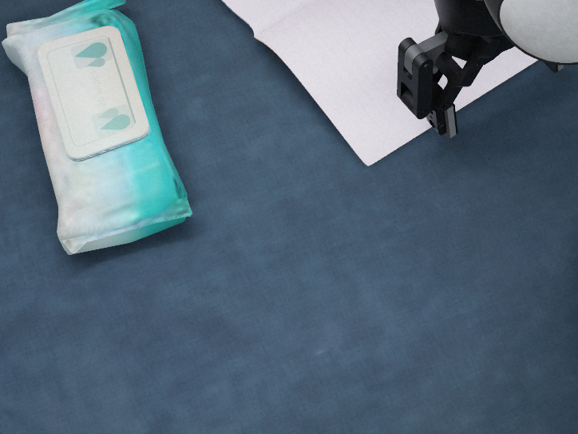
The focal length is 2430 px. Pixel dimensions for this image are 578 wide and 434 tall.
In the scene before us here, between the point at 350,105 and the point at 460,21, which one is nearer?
the point at 460,21

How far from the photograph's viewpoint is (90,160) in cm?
169.5

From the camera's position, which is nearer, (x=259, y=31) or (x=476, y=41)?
(x=476, y=41)

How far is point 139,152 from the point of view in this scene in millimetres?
1694

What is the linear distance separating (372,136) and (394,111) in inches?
1.00

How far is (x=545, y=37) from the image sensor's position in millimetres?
1420

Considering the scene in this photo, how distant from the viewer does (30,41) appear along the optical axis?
1764 millimetres

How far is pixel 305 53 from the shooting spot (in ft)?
5.768

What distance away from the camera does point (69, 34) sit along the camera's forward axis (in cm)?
176.0

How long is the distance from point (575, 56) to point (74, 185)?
16.31 inches

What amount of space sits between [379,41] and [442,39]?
0.442 feet

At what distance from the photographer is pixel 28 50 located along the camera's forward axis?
176.1 cm

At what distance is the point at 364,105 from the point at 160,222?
17.1 cm

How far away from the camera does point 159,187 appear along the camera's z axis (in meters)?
1.687

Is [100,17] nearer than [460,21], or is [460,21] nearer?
[460,21]

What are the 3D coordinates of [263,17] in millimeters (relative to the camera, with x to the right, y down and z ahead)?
(-19, -147, 1796)

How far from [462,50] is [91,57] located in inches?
10.95

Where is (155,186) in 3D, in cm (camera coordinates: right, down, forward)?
(-9.3, -2.1, 168.6)

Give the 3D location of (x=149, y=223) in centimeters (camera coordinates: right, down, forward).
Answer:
(-9.7, 0.4, 168.8)

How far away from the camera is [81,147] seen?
169.6 centimetres

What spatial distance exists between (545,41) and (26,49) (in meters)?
0.481
